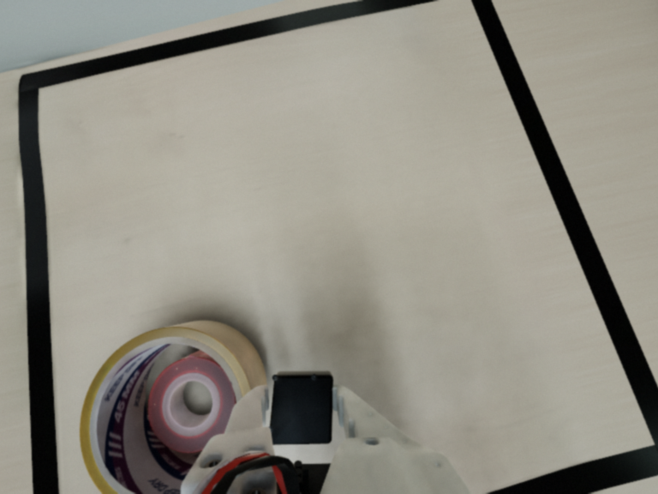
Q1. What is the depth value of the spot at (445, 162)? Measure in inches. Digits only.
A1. 8.9

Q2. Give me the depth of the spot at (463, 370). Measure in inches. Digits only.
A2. 7.8

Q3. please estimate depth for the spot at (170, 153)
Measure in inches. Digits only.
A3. 8.3

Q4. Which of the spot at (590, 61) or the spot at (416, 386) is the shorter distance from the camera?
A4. spot at (416, 386)

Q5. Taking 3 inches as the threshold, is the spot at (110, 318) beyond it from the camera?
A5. Yes

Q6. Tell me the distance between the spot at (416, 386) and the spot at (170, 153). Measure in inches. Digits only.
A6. 10.2

